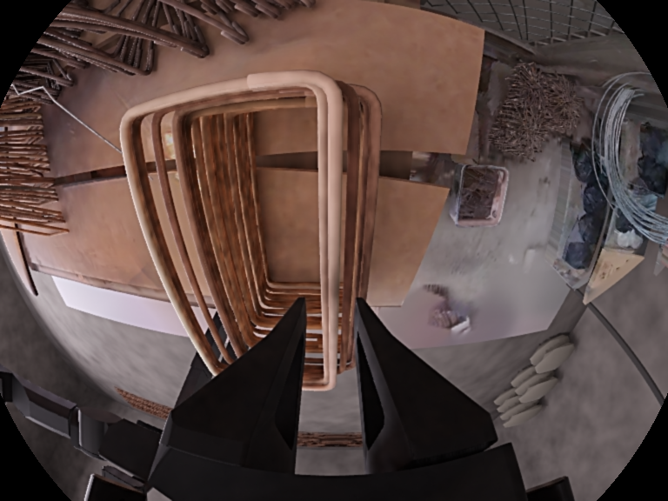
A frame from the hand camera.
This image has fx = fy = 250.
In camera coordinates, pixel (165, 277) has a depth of 11.7 cm.
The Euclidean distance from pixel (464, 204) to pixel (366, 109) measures 130.8 cm.
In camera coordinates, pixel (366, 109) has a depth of 9.7 cm.
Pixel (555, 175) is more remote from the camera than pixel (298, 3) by 101.2 cm.
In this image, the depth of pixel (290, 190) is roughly 23.3 cm.
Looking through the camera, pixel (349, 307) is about 14.2 cm away.
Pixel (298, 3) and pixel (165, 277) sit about 23.9 cm from each other.
